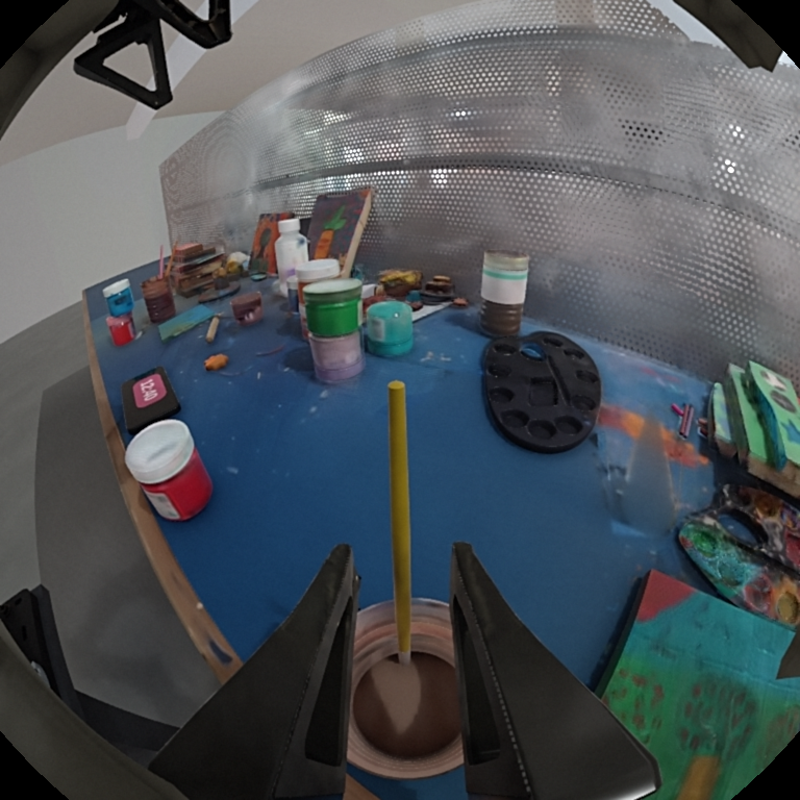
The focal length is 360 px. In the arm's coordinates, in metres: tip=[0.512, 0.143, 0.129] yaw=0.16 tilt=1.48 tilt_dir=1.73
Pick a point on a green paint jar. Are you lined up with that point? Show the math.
Green paint jar: pixel (329, 321)
Going straight down, the gripper lands at: (404, 603)
Offset right in the image ≈ -0.075 m
Offset up in the image ≈ 0.291 m
Image right, in the arm's axes = (cos(yaw), sin(yaw)) = (cos(0.16), sin(0.16)) = (0.987, 0.159)
Image up, in the arm's axes = (-sin(yaw), cos(yaw)) = (-0.159, 0.987)
Move = offset right * image right + offset up * image up = -0.075 * (0.987, 0.159) + 0.291 * (-0.159, 0.987) = (-0.120, 0.275) m
New position = tip + move = (0.512, 0.143) + (-0.120, 0.275) = (0.392, 0.418) m
Distance to move = sqrt((-0.120)^2 + 0.275^2) = 0.300 m
Lined up (within 0.02 m)? 0.300 >= 0.02, so no
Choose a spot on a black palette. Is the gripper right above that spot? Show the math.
Black palette: pixel (550, 416)
Going straight down, the gripper lands at: (404, 603)
Offset right in the image ≈ 0.140 m
Offset up in the image ≈ 0.204 m
Image right, in the arm's axes = (cos(yaw), sin(yaw)) = (cos(0.16), sin(0.16)) = (0.987, 0.159)
Image up, in the arm's axes = (-sin(yaw), cos(yaw)) = (-0.159, 0.987)
Move = offset right * image right + offset up * image up = 0.140 * (0.987, 0.159) + 0.204 * (-0.159, 0.987) = (0.106, 0.224) m
New position = tip + move = (0.512, 0.143) + (0.106, 0.224) = (0.618, 0.367) m
Distance to move = sqrt(0.106^2 + 0.224^2) = 0.248 m
Lined up (within 0.02 m)? 0.248 >= 0.02, so no
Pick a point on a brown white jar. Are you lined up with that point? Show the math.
Brown white jar: pixel (509, 264)
Going straight down, the gripper lands at: (404, 603)
Offset right in the image ≈ 0.145 m
Offset up in the image ≈ 0.406 m
Image right, in the arm's axes = (cos(yaw), sin(yaw)) = (cos(0.16), sin(0.16)) = (0.987, 0.159)
Image up, in the arm's axes = (-sin(yaw), cos(yaw)) = (-0.159, 0.987)
Move = offset right * image right + offset up * image up = 0.145 * (0.987, 0.159) + 0.406 * (-0.159, 0.987) = (0.079, 0.424) m
New position = tip + move = (0.512, 0.143) + (0.079, 0.424) = (0.591, 0.567) m
Distance to move = sqrt(0.079^2 + 0.424^2) = 0.431 m
Lined up (within 0.02 m)? 0.431 >= 0.02, so no
